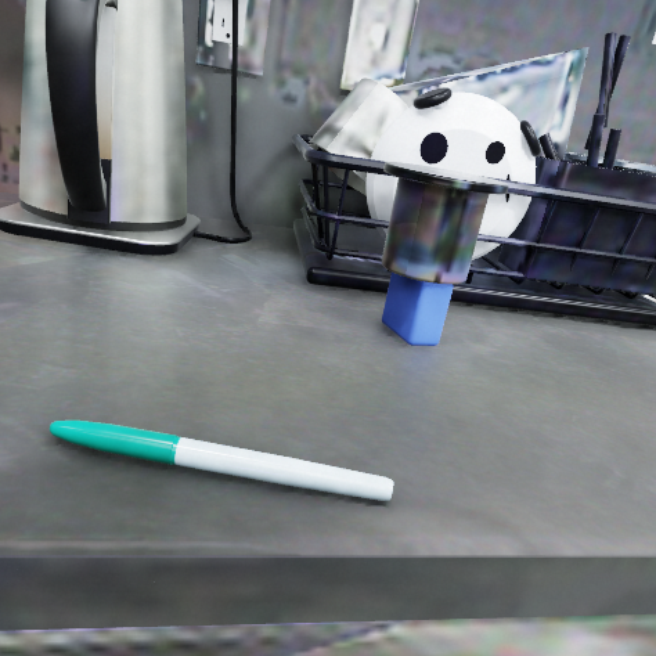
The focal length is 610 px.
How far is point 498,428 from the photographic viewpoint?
33.5 cm

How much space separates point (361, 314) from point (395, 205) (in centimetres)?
9.8

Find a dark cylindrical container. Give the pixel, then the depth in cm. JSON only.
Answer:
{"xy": [418, 252], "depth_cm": 41.7}

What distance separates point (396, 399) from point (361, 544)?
138mm

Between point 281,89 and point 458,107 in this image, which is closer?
point 458,107

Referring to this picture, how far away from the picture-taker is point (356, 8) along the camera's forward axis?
726 millimetres

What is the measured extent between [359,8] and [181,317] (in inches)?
18.79

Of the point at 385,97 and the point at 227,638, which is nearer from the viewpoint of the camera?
the point at 227,638

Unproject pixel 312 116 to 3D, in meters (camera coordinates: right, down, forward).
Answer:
(-0.020, -0.244, 0.759)

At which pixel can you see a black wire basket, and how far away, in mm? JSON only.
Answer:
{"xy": [626, 242], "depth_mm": 567}

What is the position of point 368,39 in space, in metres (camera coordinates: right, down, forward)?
(0.045, -0.319, 0.738)

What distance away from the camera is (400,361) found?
40.8 centimetres

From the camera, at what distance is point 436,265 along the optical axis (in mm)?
417

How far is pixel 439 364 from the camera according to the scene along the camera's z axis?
1.361ft

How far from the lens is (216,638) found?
0.25 meters

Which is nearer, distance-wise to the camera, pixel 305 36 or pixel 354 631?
pixel 354 631

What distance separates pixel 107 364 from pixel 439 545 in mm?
202

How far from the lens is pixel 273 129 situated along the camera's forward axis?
0.75 metres

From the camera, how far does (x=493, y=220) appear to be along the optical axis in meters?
0.55

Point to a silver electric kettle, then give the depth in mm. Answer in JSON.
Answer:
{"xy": [121, 158], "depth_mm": 542}
